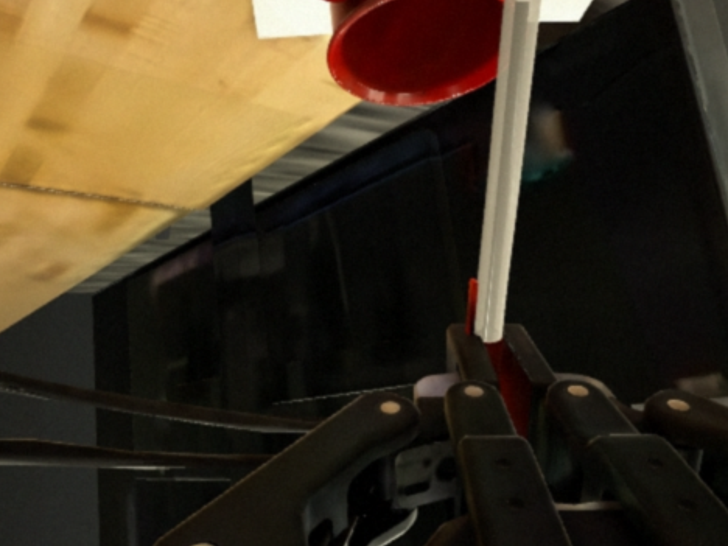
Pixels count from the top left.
Comparing the surface at (175,70) with the pen at (490,321), the object at greater depth is the surface at (175,70).
Comparing the surface at (176,131) with the surface at (445,501), the object at greater depth is the surface at (176,131).
Comparing the surface at (249,114) with the surface at (389,450), the object at greater depth is the surface at (249,114).
Comparing the surface at (707,103) with the surface at (383,66), the object at greater depth is the surface at (707,103).
The pen at (490,321) and the surface at (445,501) sit about 4.9 cm from each other.
